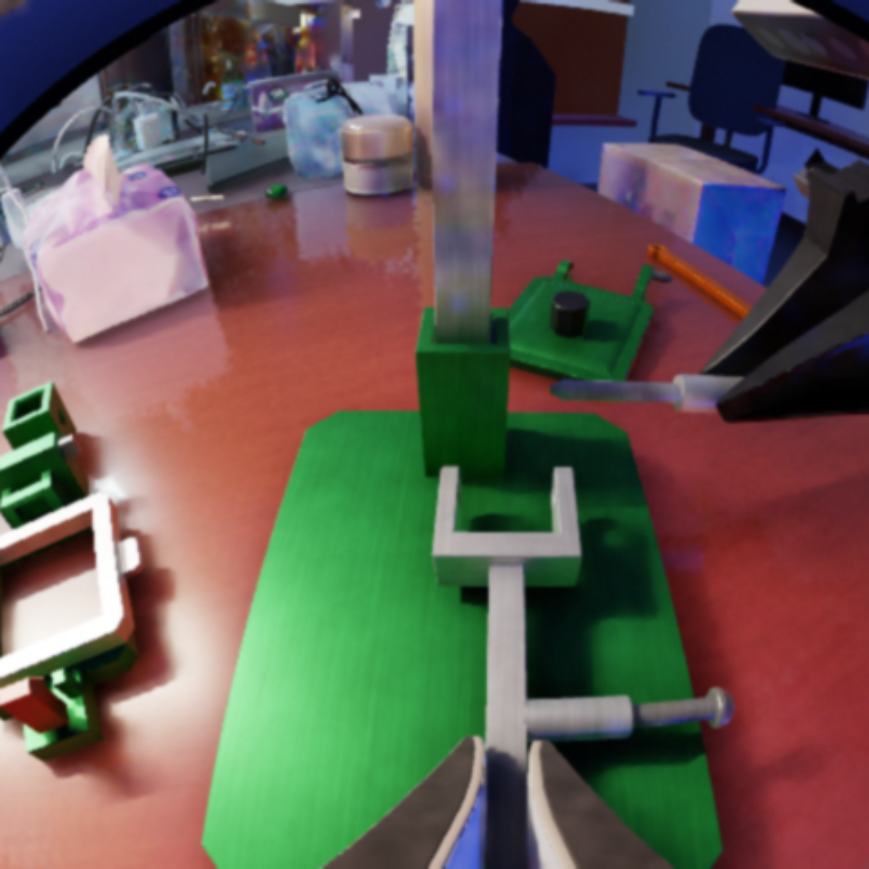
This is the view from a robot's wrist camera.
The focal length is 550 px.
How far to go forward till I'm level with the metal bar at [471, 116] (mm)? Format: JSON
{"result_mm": 24}

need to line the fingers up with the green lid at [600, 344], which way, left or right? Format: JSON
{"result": "right"}

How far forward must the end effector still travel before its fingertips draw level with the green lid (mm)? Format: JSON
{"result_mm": 158}

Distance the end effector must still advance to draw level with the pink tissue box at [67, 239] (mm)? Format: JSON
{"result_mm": 144}

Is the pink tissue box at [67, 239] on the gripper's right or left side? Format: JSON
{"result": "left"}

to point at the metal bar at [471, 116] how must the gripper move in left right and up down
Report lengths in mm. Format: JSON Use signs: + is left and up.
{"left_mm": 7, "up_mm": 126}

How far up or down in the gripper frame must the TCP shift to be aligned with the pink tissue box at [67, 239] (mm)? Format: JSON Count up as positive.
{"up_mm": 152}

